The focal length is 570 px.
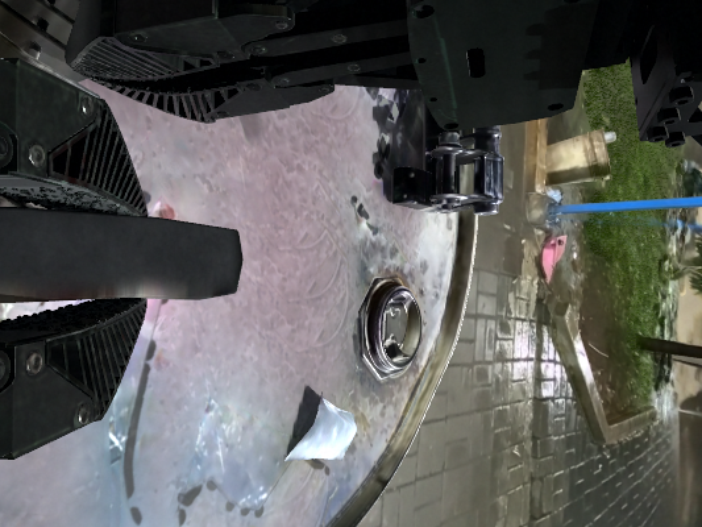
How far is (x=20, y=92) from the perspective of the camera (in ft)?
0.40

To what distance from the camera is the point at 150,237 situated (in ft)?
0.61

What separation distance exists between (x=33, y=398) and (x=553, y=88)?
0.17 m

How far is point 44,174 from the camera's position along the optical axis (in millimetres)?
130

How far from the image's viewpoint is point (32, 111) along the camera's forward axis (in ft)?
0.41

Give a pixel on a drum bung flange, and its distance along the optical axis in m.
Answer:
[368, 339], 0.420 m

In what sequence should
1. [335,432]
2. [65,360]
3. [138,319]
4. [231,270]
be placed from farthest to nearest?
[335,432], [231,270], [138,319], [65,360]

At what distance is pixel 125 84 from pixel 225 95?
0.04 m

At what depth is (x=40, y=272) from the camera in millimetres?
152

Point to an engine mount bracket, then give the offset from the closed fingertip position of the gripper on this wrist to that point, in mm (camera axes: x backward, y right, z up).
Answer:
(444, 171), offset (-233, 146, 68)

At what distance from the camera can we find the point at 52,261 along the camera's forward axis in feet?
0.51

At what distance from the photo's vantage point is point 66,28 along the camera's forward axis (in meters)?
0.22

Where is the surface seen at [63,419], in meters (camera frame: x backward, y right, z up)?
(-0.138, -0.068, -0.037)

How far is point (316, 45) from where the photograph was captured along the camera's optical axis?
0.578ft

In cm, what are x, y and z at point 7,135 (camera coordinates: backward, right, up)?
(-11.8, -7.0, 2.6)

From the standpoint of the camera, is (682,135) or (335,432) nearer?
(682,135)

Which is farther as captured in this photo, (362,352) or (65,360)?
(362,352)

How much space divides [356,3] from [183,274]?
0.339ft

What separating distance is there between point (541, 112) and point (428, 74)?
50 mm
